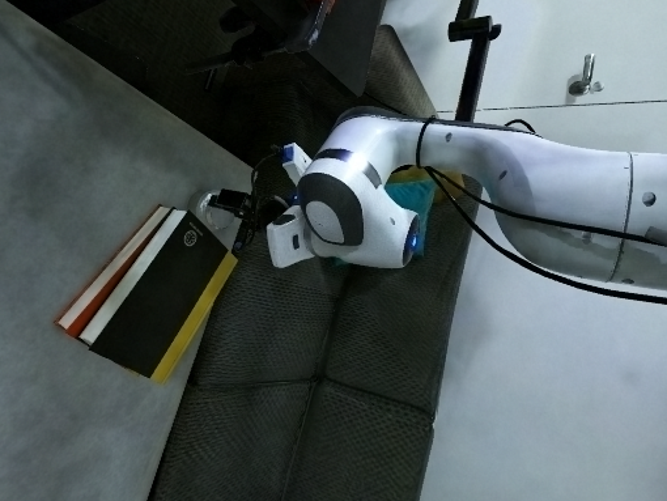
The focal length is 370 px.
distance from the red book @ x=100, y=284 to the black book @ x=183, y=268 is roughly 126 mm
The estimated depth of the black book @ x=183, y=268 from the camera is 580 mm.
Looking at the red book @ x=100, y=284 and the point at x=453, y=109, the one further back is the point at x=453, y=109.
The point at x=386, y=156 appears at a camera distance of 459 mm.
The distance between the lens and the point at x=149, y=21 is 922 mm.
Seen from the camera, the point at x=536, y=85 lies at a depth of 1469 mm.
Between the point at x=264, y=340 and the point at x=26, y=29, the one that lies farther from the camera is the point at x=264, y=340.
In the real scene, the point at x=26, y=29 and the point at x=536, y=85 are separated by 1616 mm, point to point.
